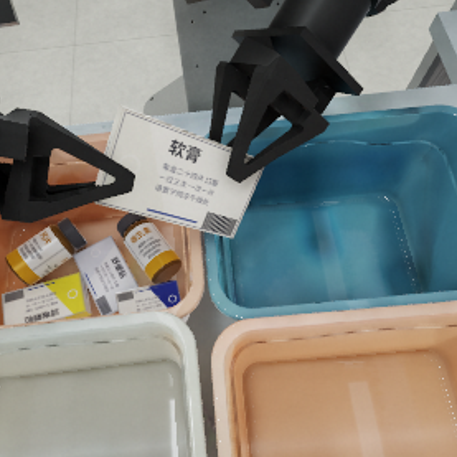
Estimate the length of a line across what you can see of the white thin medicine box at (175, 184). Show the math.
True size ≈ 7.1 cm
Opposite edges: (165, 220), (192, 132)
Size in the image = √((192 - 165)² + (220 - 132)²) = 92 px
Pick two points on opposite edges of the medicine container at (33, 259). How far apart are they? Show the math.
True size ≈ 8.2 cm
Opposite edges: (14, 273), (65, 237)
Size in the image = √((65 - 14)² + (273 - 237)²) = 62 px
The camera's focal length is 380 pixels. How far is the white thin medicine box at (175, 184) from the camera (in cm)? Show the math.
Distance = focal length × true size / size in the image = 380 × 7.1 / 92 = 29.3 cm
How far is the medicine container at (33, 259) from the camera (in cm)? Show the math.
Distance = focal length × true size / size in the image = 380 × 8.2 / 62 = 50.3 cm
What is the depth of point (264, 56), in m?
0.266
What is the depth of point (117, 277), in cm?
53.8
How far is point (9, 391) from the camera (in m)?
0.506
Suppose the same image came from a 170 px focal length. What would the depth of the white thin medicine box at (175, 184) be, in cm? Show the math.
Distance = focal length × true size / size in the image = 170 × 7.1 / 92 = 13.1 cm
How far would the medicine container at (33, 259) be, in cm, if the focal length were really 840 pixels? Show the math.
Distance = focal length × true size / size in the image = 840 × 8.2 / 62 = 111.1 cm
